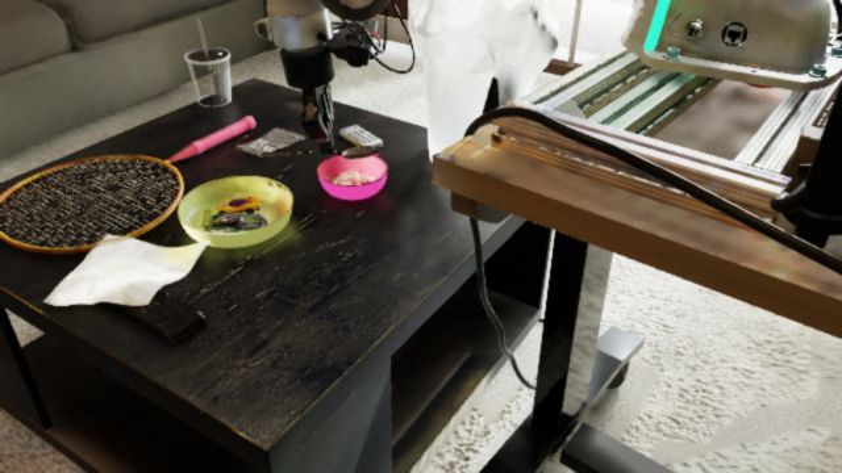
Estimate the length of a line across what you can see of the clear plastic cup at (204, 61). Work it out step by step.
Real size ≈ 8.8 cm
Edges: (186, 62), (230, 61)
Size in the image = √((230 − 186)² + (62 − 61)²) = 44 px
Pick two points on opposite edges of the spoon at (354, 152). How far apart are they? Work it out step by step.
Real size ≈ 7.4 cm
Edges: (335, 152), (381, 152)
Size in the image = 381 − 335 = 46 px
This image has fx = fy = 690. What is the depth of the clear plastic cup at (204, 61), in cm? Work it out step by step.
Depth = focal length × real size / size in the image = 690 × 8.8 / 44 = 138.0 cm
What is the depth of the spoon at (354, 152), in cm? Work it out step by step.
Depth = focal length × real size / size in the image = 690 × 7.4 / 46 = 111.0 cm
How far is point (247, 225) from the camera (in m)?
1.08
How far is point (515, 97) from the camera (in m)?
1.19
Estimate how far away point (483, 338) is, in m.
1.41
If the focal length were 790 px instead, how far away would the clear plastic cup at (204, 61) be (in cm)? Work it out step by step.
Depth = focal length × real size / size in the image = 790 × 8.8 / 44 = 158.0 cm
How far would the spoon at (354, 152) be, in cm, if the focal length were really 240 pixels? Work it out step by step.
Depth = focal length × real size / size in the image = 240 × 7.4 / 46 = 38.6 cm
